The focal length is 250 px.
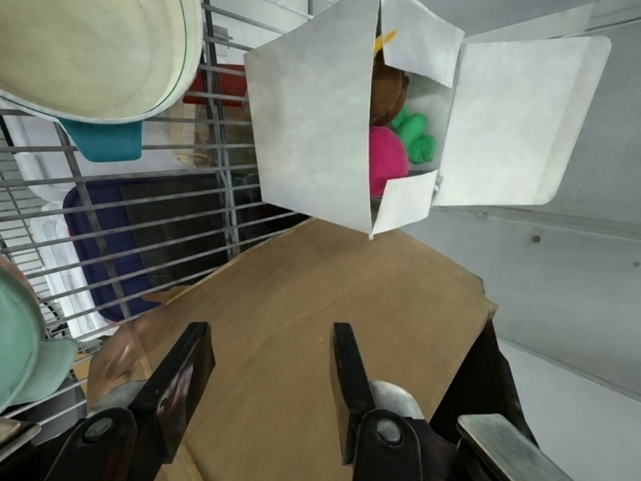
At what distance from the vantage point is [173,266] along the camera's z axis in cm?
56.2

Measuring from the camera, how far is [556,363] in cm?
82.9

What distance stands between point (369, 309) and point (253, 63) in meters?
0.238

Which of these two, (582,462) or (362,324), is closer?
(362,324)

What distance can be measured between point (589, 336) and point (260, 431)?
1.040 metres

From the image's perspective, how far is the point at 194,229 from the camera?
581 millimetres

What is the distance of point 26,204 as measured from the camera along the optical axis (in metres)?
0.602

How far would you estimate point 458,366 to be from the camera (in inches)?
8.02

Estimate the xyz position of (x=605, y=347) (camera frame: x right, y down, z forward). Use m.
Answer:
(0.799, 0.309, 0.749)

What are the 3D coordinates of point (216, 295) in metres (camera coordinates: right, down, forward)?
(-0.100, 0.053, 0.224)

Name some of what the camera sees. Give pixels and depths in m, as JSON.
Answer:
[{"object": "white box", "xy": [326, 101], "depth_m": 0.178}]

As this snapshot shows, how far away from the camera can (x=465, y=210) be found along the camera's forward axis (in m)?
0.900

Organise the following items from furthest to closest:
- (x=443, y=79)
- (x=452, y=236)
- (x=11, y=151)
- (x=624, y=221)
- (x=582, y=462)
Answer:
(x=452, y=236), (x=624, y=221), (x=582, y=462), (x=443, y=79), (x=11, y=151)

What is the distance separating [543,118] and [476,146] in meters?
0.056

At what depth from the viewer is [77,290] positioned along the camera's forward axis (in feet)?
0.571

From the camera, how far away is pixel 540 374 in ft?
2.596

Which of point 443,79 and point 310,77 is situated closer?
point 310,77

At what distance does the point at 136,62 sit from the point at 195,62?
61mm
